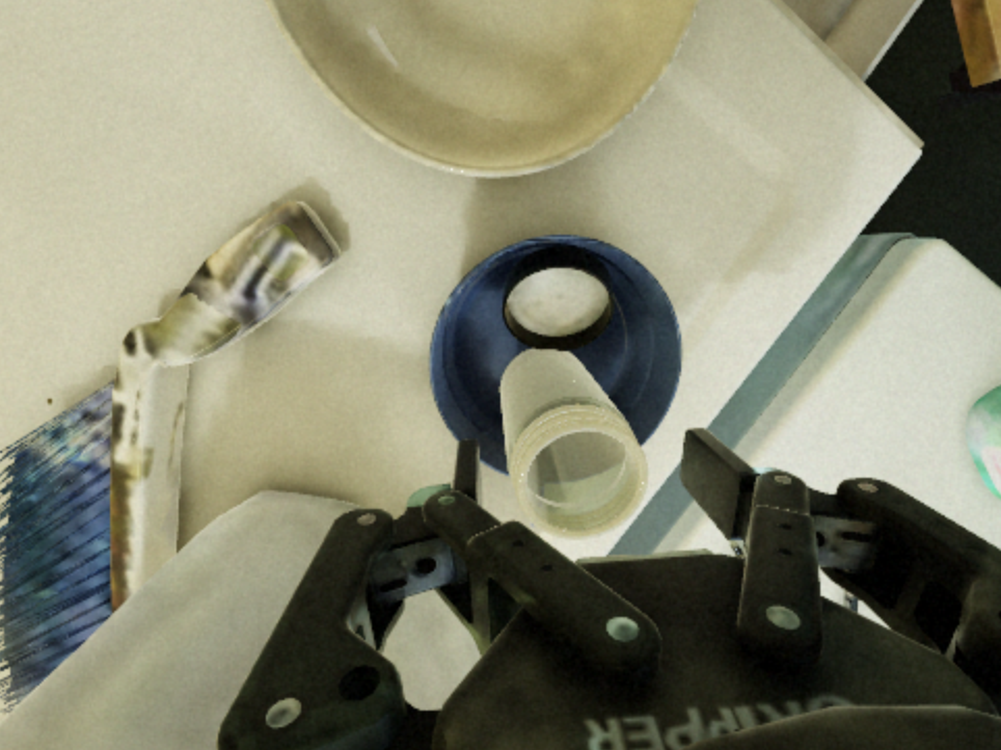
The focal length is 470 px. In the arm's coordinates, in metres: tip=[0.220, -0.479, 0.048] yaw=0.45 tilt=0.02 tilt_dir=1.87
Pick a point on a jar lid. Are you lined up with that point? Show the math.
Jar lid: pixel (580, 289)
Going straight down, the gripper lands at: (551, 387)
Error right in the picture ~ 0.011 m
Error up in the picture ~ 0.050 m
Picture right, in the arm's axes = (cos(yaw), sin(yaw)) = (cos(0.45), sin(0.45)) = (0.900, 0.435)
Picture up, in the arm's axes = (-sin(yaw), cos(yaw)) = (-0.435, 0.900)
Move = error right * picture right + error up * picture up = 0.011 * (0.900, 0.435) + 0.050 * (-0.435, 0.900) = (-0.012, 0.050) m
New position = tip + move = (0.220, -0.479) + (-0.012, 0.050) = (0.208, -0.429) m
Length of the move = sqrt((-0.012)**2 + 0.050**2) = 0.051 m
Lined up (within 0.02 m)? 0.051 >= 0.02, so no
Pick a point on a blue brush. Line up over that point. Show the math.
Blue brush: pixel (94, 551)
Going straight down, the gripper lands at: (551, 387)
Error right in the picture ~ -0.235 m
Error up in the picture ~ -0.069 m
Picture right, in the arm's axes = (cos(yaw), sin(yaw)) = (cos(0.45), sin(0.45)) = (0.900, 0.435)
Picture up, in the arm's axes = (-sin(yaw), cos(yaw)) = (-0.435, 0.900)
Move = error right * picture right + error up * picture up = -0.235 * (0.900, 0.435) + (-0.069) * (-0.435, 0.900) = (-0.181, -0.164) m
New position = tip + move = (0.220, -0.479) + (-0.181, -0.164) = (0.039, -0.643) m
Length of the move = sqrt((-0.181)**2 + (-0.164)**2) = 0.244 m
Already lined up (within 0.02 m)? 0.244 >= 0.02, so no
